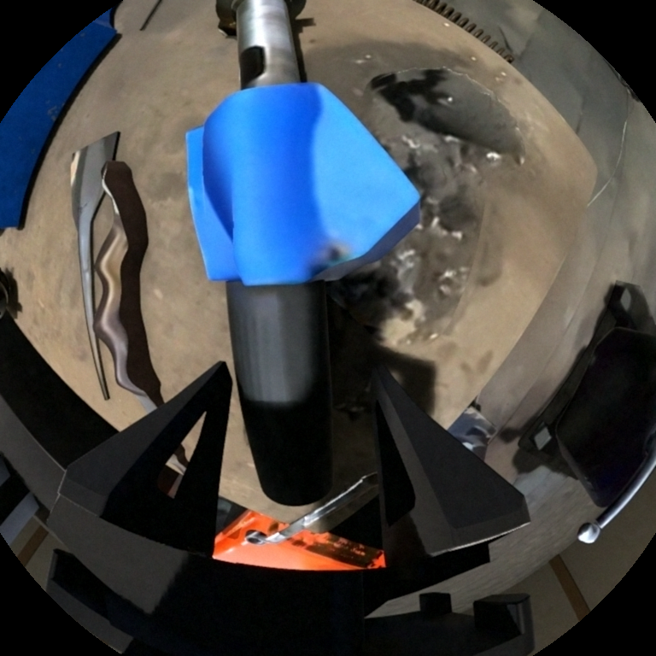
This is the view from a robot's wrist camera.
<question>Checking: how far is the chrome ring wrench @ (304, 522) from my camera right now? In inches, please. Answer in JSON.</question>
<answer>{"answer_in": 7.0}</answer>
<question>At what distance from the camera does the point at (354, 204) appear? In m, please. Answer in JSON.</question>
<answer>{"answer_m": 0.079}</answer>
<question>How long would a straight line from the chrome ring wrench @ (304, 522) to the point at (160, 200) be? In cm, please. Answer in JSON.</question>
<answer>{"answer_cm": 24.9}</answer>
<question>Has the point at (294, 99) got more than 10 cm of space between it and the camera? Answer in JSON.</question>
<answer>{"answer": false}</answer>
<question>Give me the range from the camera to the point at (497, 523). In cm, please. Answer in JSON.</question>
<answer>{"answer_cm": 3.2}</answer>
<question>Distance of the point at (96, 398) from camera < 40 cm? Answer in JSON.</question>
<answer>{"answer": true}</answer>
